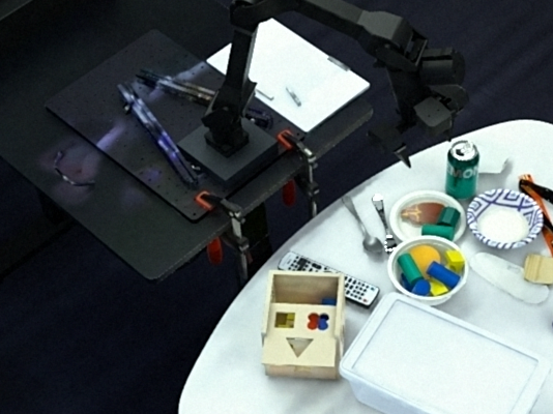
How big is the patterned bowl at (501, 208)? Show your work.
True span ≈ 14.8 cm
Edges: (467, 218), (542, 218)
Span in pixels = 542 - 467 = 75 px
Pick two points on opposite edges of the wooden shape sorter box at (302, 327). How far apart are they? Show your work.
True span ≈ 19.8 cm
Edges: (300, 377), (305, 271)
Span in pixels = sqrt((305 - 300)^2 + (377 - 271)^2) = 106 px
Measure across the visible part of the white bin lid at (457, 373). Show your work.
True span ≈ 33.3 cm
Edges: (361, 330), (533, 408)
Span in pixels = sqrt((533 - 361)^2 + (408 - 330)^2) = 189 px
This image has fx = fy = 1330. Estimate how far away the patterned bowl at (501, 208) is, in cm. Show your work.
Depth = focal length * true span / span in pixels = 1330 * 14.8 / 75 = 262.5 cm
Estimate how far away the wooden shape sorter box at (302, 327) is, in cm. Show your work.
Depth = focal length * true span / span in pixels = 1330 * 19.8 / 106 = 248.4 cm
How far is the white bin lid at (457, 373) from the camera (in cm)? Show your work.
Depth = focal length * true span / span in pixels = 1330 * 33.3 / 189 = 234.3 cm
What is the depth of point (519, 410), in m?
2.254
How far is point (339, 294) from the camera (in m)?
2.392
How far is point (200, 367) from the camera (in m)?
2.470
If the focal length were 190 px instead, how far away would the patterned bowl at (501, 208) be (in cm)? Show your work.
Depth = focal length * true span / span in pixels = 190 * 14.8 / 75 = 37.5 cm
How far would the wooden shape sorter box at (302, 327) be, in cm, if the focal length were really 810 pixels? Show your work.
Depth = focal length * true span / span in pixels = 810 * 19.8 / 106 = 151.3 cm
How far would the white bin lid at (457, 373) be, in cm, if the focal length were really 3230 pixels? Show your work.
Depth = focal length * true span / span in pixels = 3230 * 33.3 / 189 = 569.1 cm
